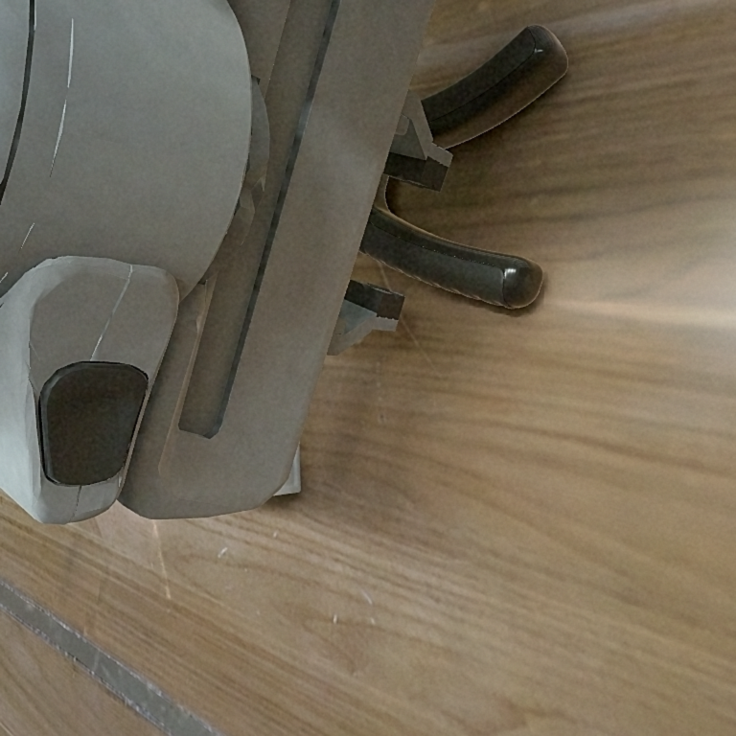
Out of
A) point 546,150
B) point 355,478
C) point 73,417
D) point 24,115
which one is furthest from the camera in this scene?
point 355,478

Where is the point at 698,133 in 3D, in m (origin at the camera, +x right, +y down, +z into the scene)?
(0.110, -0.078, 0.222)

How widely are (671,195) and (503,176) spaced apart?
6.6cm

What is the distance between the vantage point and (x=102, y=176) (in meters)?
0.117

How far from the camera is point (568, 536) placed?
0.794ft

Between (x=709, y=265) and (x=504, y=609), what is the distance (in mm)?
145

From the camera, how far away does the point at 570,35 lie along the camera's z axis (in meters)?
0.251

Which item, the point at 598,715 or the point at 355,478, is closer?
the point at 598,715

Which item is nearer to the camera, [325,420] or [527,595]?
[527,595]

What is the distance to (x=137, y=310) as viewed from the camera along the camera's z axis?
13.8cm

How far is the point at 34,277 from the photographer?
0.120 m

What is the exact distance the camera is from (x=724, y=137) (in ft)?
0.711

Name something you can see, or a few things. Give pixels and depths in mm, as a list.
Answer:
- black grip strengthener (402, 250): 268 mm

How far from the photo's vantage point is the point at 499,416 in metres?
0.261

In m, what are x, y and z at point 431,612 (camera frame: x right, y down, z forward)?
(0.027, 0.102, 0.276)

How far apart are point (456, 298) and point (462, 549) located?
10.3 centimetres

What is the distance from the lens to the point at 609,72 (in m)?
0.242

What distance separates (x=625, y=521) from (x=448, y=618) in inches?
3.36
